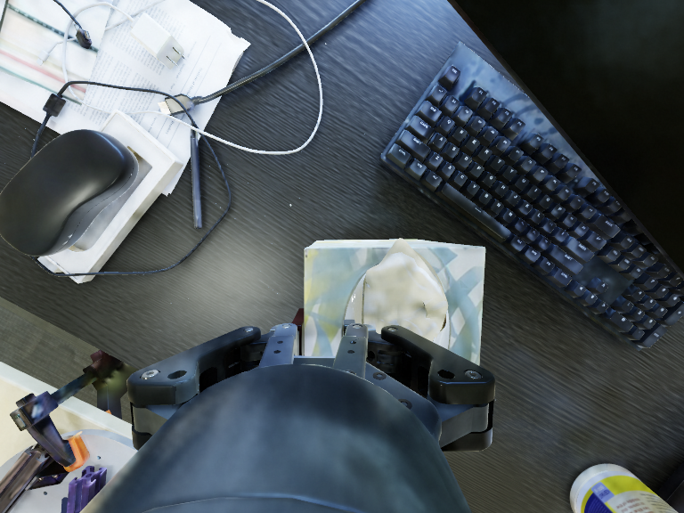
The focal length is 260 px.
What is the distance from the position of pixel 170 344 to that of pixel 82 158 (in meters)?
0.247

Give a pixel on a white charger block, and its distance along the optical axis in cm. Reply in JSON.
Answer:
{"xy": [151, 33], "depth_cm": 29.6}

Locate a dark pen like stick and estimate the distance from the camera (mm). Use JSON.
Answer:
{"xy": [195, 172], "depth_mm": 334}

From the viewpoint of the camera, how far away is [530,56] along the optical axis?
224 millimetres

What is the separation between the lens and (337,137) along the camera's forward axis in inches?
13.45

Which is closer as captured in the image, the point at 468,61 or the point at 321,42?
the point at 468,61

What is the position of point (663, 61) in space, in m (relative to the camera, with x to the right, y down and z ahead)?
(0.206, -0.125, 0.169)

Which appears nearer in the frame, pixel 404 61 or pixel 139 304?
pixel 404 61

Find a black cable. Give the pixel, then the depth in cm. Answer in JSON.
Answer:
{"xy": [187, 100], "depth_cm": 32.1}

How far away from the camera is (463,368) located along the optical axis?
0.101m

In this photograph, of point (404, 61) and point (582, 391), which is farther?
point (582, 391)

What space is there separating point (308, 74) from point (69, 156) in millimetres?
284

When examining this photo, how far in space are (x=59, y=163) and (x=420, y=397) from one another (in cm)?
41.0

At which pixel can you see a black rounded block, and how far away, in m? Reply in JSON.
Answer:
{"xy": [44, 221], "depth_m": 0.291}

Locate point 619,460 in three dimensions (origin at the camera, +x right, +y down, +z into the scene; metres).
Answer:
(0.417, 0.306, 0.396)

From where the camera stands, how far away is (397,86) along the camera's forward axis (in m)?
0.336

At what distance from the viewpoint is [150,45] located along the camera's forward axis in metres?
0.297

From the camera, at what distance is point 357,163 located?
0.345 meters

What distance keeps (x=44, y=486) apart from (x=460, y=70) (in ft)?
2.369

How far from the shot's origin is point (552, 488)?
40.0cm

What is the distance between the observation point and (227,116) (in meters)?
0.337
